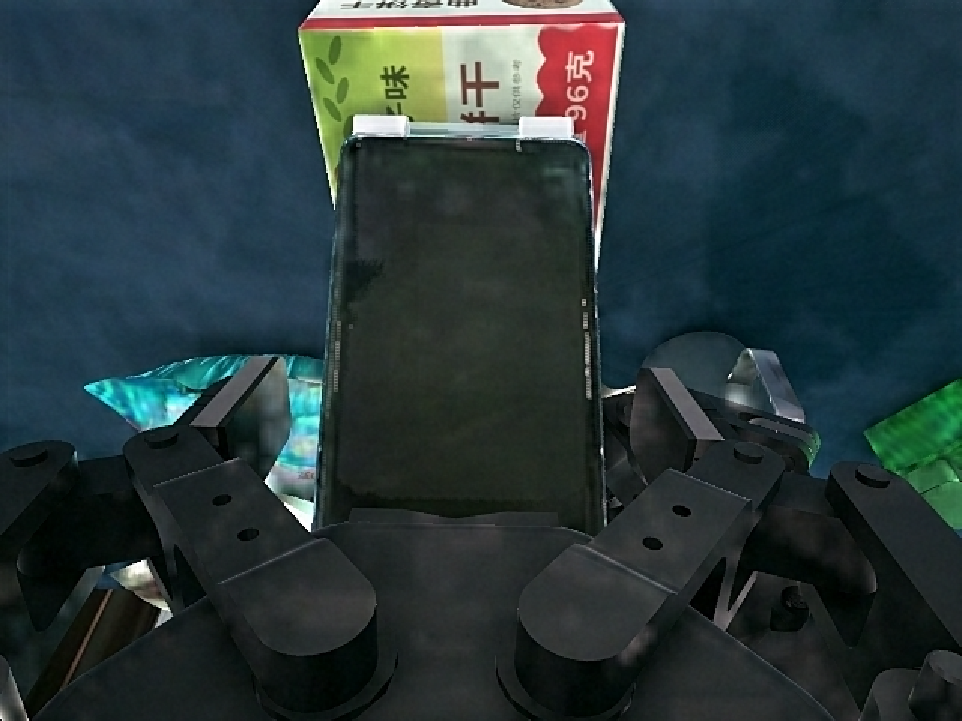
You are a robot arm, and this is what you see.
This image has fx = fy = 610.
Prompt: Say the depth of the surface at <296, 433>. Measure in m.
Response: About 0.302 m

Prompt: fingertips to the surface at <484, 196> under 0.03 m? True or false?
Response: False

Prompt: Would the surface at <448, 194> remain out ahead of the end effector after it moves 0.1 m forward? True or false?
Response: False

Prompt: Shift needed to aim at the surface at <448, 194>, excluding any forward motion? Measure in m.
Response: Left 0.004 m, then up 0.043 m

Prompt: Exercise: find the lateral displacement from the fingertips to the surface at <296, 433>. Measure in m.
Response: Left 0.086 m

